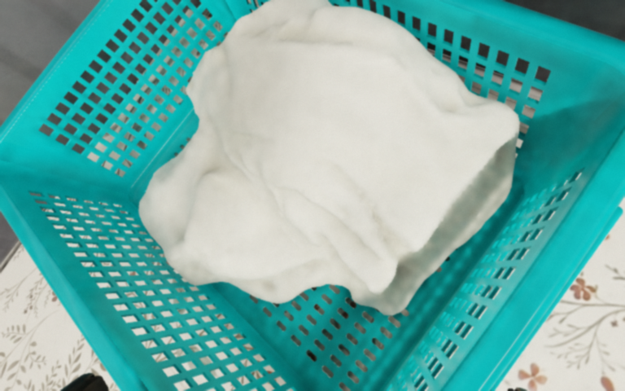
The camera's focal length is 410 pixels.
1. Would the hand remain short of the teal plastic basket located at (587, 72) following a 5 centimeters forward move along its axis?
Yes.
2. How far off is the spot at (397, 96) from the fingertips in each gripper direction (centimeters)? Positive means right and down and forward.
[+4.5, -3.5, +15.7]
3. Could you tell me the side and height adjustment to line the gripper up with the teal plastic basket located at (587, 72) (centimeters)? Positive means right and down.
[+12.1, -5.4]
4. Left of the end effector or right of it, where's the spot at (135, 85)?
left
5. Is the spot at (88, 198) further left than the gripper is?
Yes.
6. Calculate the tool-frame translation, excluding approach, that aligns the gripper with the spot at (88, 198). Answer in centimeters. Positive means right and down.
[-18.8, +6.8]
